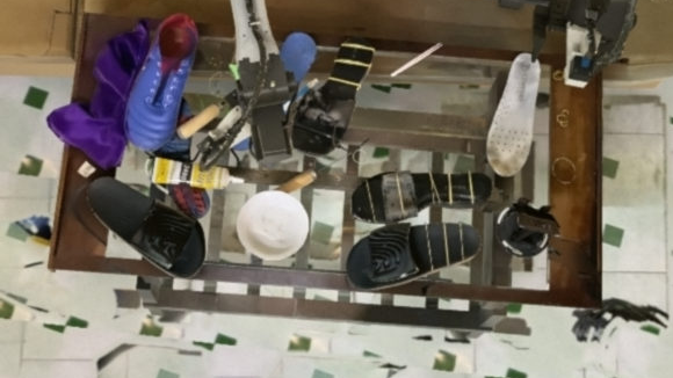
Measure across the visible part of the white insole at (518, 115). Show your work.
Physical size ≈ 6.8 cm
Edge pixels: (496, 111), (533, 118)
Size in the image = √((533 - 496)² + (118 - 111)²) = 38 px
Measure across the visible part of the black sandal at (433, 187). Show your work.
Physical size ≈ 24.6 cm
Edge pixels: (350, 204), (490, 177)
Size in the image = √((490 - 350)² + (204 - 177)²) = 143 px
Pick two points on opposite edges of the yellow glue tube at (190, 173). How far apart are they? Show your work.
Physical size ≈ 13.1 cm
Edge pixels: (153, 169), (229, 178)
Size in the image = √((229 - 153)² + (178 - 169)²) = 77 px
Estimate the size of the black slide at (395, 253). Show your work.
Physical size ≈ 23.5 cm
Edge pixels: (345, 266), (479, 233)
Size in the image = √((479 - 345)² + (266 - 233)²) = 138 px
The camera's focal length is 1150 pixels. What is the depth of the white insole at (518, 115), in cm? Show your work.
Depth = focal length × physical size / size in the image = 1150 × 6.8 / 38 = 205.8 cm
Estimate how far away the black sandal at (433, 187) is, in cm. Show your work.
Depth = focal length × physical size / size in the image = 1150 × 24.6 / 143 = 197.8 cm
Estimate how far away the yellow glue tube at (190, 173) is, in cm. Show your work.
Depth = focal length × physical size / size in the image = 1150 × 13.1 / 77 = 195.6 cm
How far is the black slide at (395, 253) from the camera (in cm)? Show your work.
Depth = focal length × physical size / size in the image = 1150 × 23.5 / 138 = 195.8 cm
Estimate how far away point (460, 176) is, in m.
1.975
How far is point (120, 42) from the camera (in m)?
2.016
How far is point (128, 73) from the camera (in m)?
1.992
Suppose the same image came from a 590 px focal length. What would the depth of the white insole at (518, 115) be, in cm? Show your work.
Depth = focal length × physical size / size in the image = 590 × 6.8 / 38 = 105.6 cm
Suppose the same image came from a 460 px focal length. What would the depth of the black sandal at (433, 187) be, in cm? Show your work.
Depth = focal length × physical size / size in the image = 460 × 24.6 / 143 = 79.1 cm
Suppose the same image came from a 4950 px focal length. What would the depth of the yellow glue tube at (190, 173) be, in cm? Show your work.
Depth = focal length × physical size / size in the image = 4950 × 13.1 / 77 = 842.1 cm
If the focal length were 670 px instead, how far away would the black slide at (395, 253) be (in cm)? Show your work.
Depth = focal length × physical size / size in the image = 670 × 23.5 / 138 = 114.1 cm
